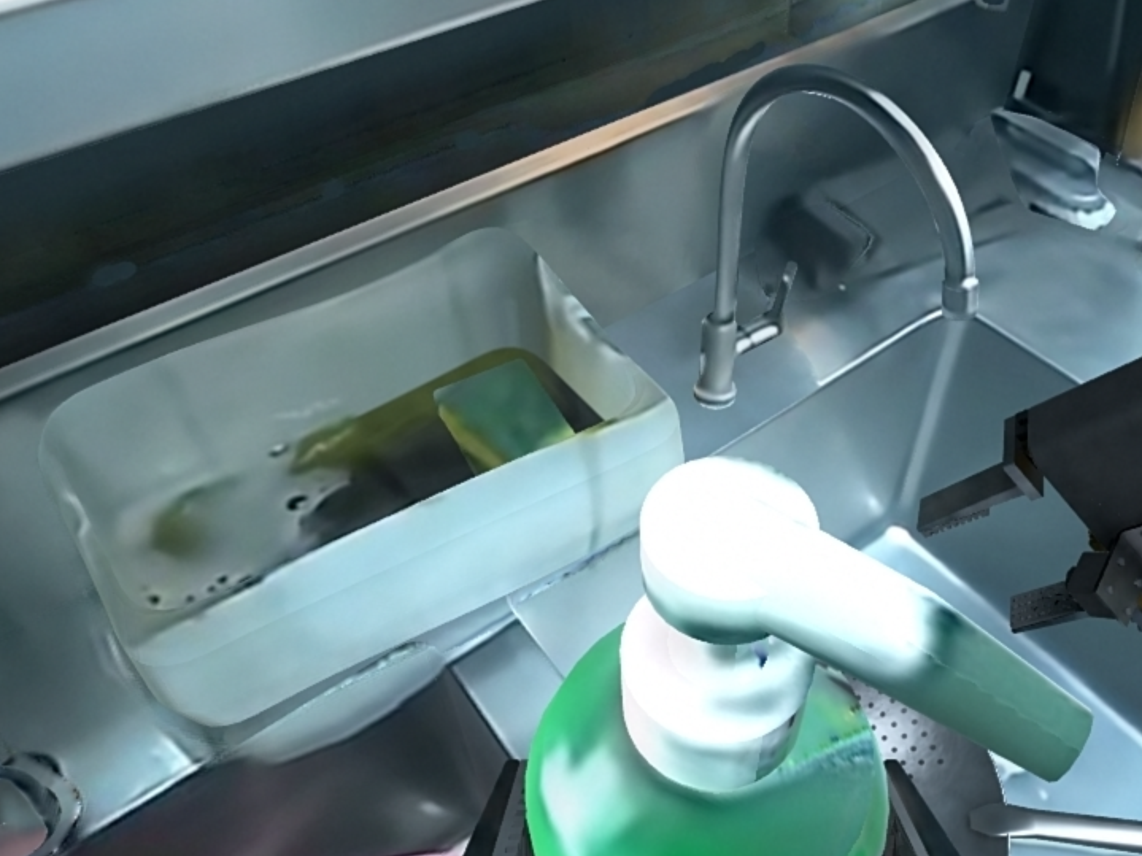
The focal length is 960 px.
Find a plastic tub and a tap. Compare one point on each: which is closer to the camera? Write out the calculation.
Plastic tub: at (235, 467), depth ~ 62.7 cm
Tap: at (847, 91), depth ~ 50.2 cm
Compare the depths: 50.2 < 62.7
Answer: tap
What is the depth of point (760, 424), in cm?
72.9
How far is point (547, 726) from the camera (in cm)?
18.0
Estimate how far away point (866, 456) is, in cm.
88.8
